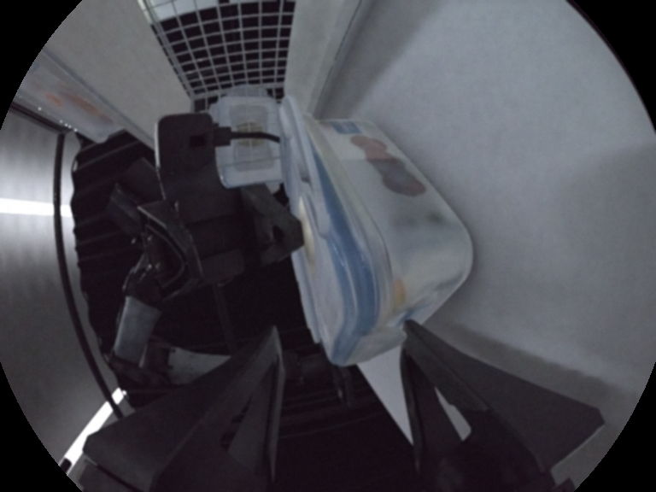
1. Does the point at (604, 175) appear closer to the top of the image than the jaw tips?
yes
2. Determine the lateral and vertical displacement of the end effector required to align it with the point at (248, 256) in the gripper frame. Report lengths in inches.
left: 2.9 inches, down: 0.6 inches
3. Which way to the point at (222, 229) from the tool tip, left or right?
left
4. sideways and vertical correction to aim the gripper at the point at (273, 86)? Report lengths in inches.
left: 4.1 inches, up: 7.8 inches
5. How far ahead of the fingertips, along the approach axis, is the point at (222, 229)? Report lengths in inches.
approx. 3.7 inches
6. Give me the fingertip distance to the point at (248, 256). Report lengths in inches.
approx. 5.2 inches
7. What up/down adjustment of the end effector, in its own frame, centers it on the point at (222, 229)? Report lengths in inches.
up: 0.6 inches
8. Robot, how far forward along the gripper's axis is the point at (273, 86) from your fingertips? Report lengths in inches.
approx. 15.2 inches
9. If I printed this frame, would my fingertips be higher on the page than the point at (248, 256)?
no
